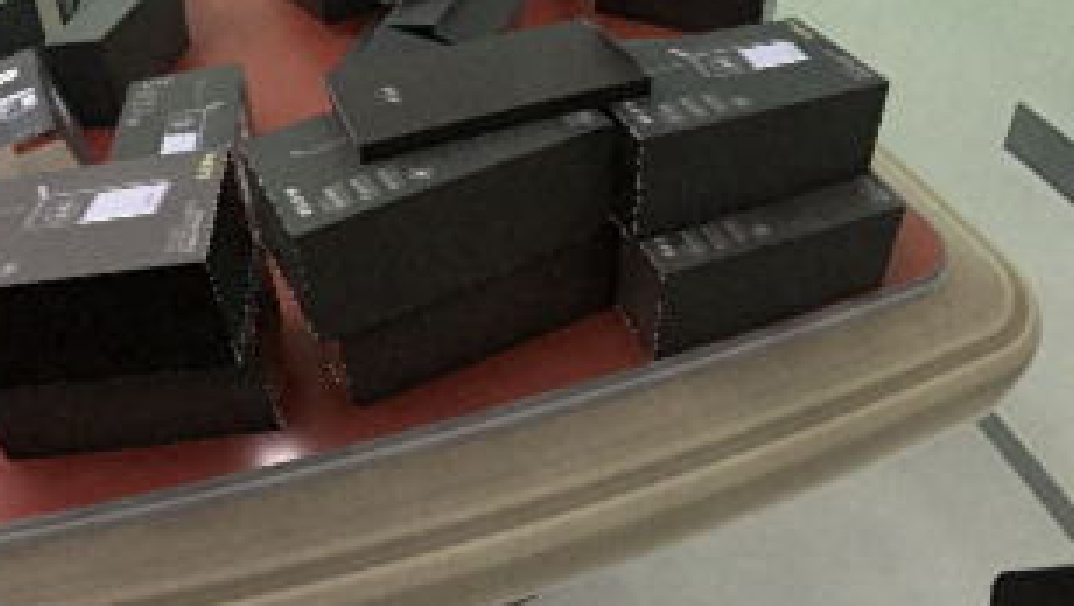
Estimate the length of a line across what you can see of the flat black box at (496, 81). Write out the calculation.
Physical span ≈ 16.6 cm
Edge pixels: (340, 120), (628, 49)
Span in the image = √((628 − 340)² + (120 − 49)²) = 297 px
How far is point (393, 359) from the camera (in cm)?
47.0
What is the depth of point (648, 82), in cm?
46.3
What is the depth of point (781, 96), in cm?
46.7
